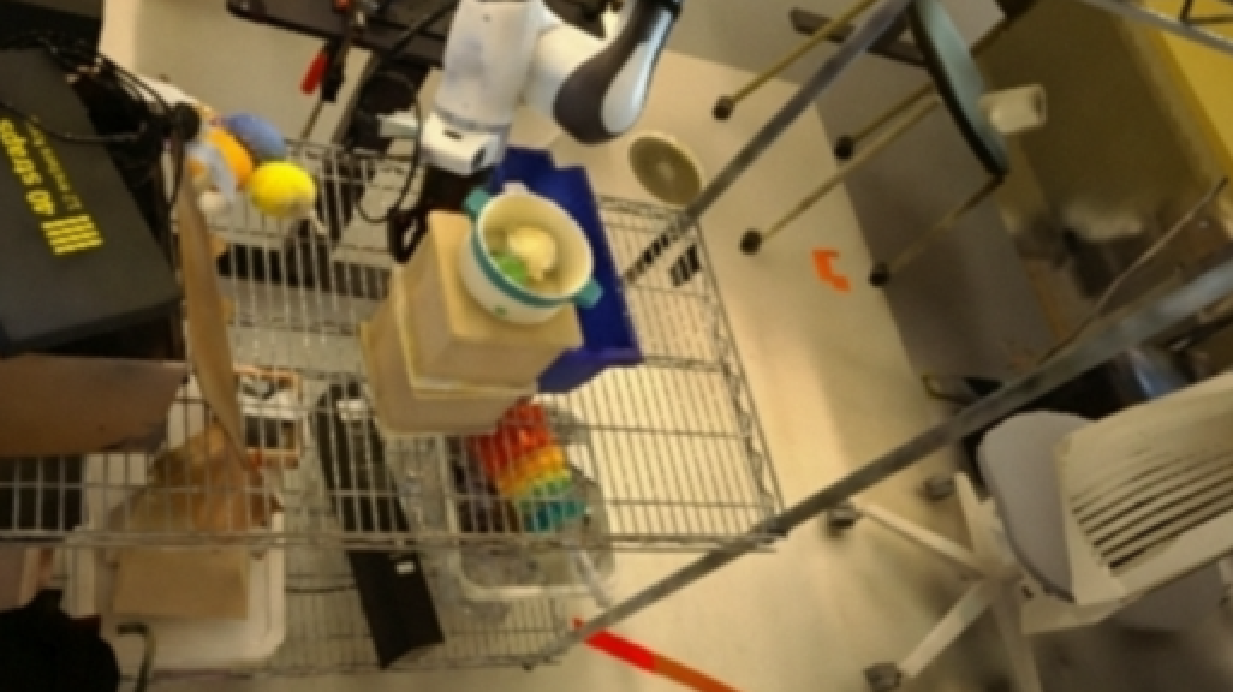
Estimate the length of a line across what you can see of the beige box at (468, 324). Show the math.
Physical size ≈ 19.7 cm
Edges: (397, 266), (535, 379)
Size in pixels = sqrt((535 - 397)^2 + (379 - 266)^2) = 178 px
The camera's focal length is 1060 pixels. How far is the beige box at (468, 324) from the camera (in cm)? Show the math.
Distance from the camera = focal length * physical size / size in pixels = 1060 * 19.7 / 178 = 117.3 cm
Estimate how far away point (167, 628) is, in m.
1.424
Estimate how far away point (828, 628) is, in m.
2.320
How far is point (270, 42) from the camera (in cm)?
240.0
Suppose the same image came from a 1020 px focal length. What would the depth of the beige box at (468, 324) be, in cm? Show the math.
Distance from the camera = focal length * physical size / size in pixels = 1020 * 19.7 / 178 = 112.9 cm
